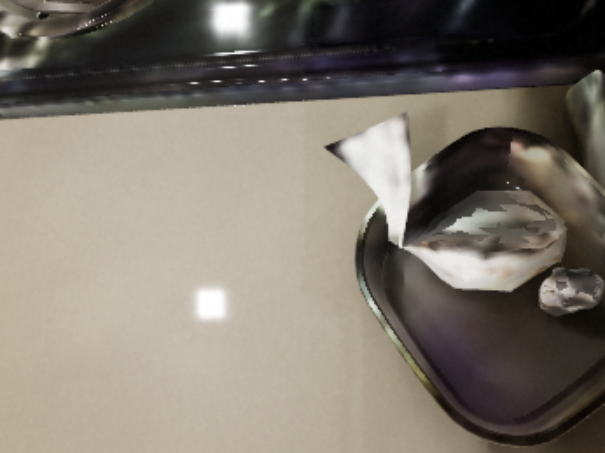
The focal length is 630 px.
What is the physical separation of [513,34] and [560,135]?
0.083 meters

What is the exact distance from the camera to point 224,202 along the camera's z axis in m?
0.420

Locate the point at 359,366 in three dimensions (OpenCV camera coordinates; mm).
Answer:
(34, 81, 370)

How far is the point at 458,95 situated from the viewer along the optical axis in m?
0.415

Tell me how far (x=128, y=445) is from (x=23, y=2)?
0.353 m

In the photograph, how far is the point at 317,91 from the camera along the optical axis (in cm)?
45.0

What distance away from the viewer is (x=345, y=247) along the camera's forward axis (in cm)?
39.5

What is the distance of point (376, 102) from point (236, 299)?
6.37 inches

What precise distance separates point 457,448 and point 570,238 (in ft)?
0.444

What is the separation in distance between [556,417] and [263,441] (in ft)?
0.523

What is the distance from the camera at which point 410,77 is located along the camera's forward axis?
430 mm

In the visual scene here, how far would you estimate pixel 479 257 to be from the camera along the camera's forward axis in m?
0.319

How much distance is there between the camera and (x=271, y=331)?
1.266ft

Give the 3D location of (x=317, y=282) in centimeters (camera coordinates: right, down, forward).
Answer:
(1.0, 3.4, 39.1)

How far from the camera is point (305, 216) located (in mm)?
407

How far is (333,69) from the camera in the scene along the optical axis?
0.436 meters

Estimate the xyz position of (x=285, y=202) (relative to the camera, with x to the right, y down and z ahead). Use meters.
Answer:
(-0.010, -0.017, 0.412)
